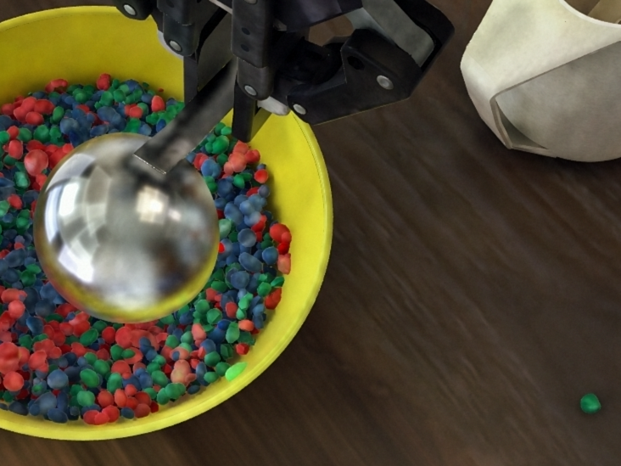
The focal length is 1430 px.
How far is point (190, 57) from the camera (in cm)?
47.0
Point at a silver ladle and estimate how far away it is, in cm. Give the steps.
Pixel: (111, 201)
Opposite edges: (48, 176), (210, 192)
Size in the image = √((210 - 48)² + (192 - 176)²) = 163 px
Physical size ≈ 5.3 cm
Distance = focal length · physical size / size in the image = 1430 · 5.3 / 163 = 46.5 cm
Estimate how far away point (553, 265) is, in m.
0.58
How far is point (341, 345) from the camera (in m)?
0.56
